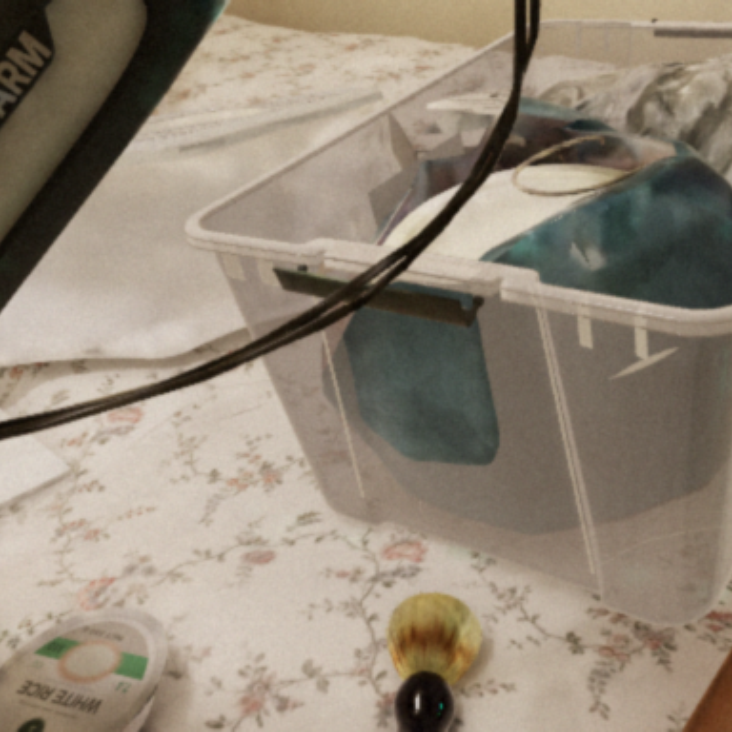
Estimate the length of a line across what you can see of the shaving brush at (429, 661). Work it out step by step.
Real size: about 5.3 cm
Endpoints: (390, 661), (474, 661)
Size in pixels = 474 - 390 = 84 px
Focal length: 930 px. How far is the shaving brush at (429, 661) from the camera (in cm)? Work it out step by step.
Depth = focal length * real size / size in pixels = 930 * 5.3 / 84 = 58.7 cm
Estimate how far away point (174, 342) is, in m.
0.931
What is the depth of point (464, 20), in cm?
189.0
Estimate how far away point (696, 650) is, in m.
0.597
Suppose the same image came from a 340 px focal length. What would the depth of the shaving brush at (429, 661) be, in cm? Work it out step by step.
Depth = focal length * real size / size in pixels = 340 * 5.3 / 84 = 21.5 cm
